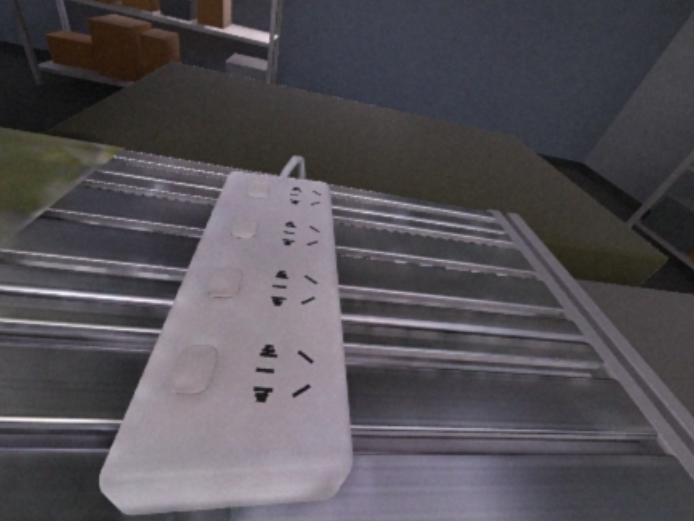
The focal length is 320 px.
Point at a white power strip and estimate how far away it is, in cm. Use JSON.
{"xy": [181, 441], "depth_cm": 9.6}
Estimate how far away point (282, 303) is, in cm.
14.3
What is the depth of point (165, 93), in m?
0.55
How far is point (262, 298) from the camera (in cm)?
14.3
